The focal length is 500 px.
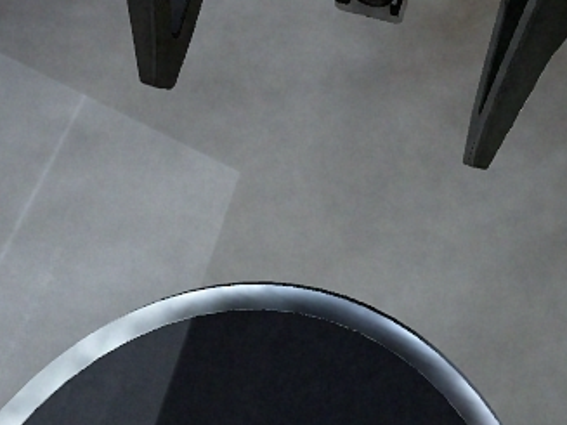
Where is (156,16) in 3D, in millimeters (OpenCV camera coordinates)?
(-32, -52, 137)

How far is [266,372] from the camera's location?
57 millimetres

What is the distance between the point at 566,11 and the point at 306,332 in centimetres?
10.1

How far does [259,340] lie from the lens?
5.9 centimetres

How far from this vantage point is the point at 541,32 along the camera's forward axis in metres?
0.111

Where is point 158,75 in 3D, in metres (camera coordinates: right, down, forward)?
(-0.034, -0.038, 0.146)

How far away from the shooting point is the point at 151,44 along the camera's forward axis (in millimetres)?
140

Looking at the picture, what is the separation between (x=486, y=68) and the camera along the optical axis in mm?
145

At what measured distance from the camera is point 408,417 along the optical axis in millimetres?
54

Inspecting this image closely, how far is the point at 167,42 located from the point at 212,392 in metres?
0.114

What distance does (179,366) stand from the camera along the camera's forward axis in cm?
5.9

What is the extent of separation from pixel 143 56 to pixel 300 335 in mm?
109

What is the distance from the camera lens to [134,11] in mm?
137

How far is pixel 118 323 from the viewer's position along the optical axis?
0.201 ft

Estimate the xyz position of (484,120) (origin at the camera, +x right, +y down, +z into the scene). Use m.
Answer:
(0.054, -0.025, 0.128)
